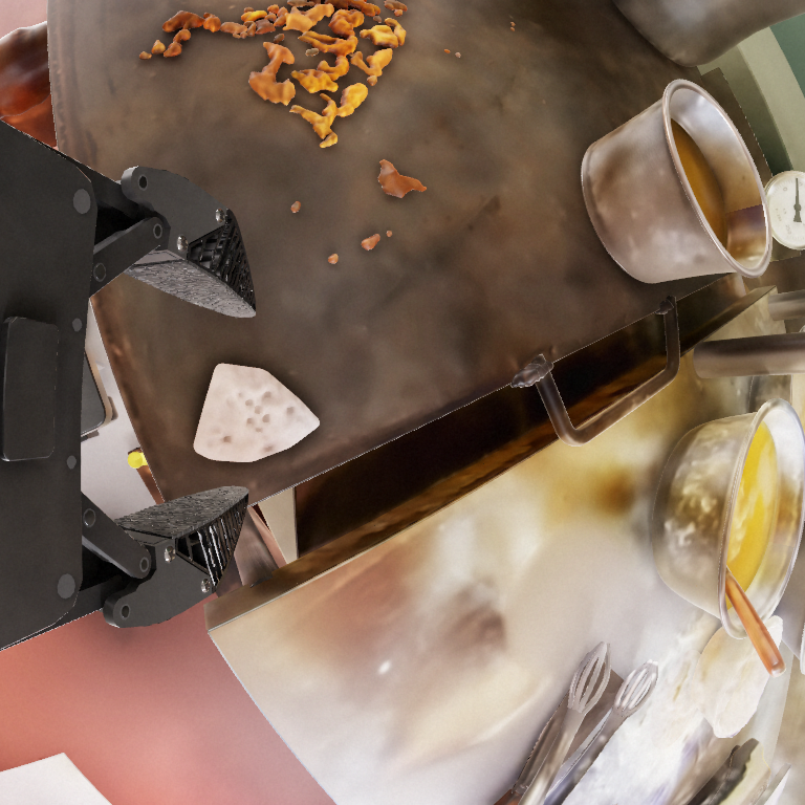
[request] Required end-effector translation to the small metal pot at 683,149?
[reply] Right 28.1 centimetres, then up 21.1 centimetres, then forward 13.9 centimetres
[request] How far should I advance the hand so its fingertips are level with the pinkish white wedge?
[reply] 1.2 centimetres
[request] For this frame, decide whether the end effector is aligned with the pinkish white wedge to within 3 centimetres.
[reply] Yes
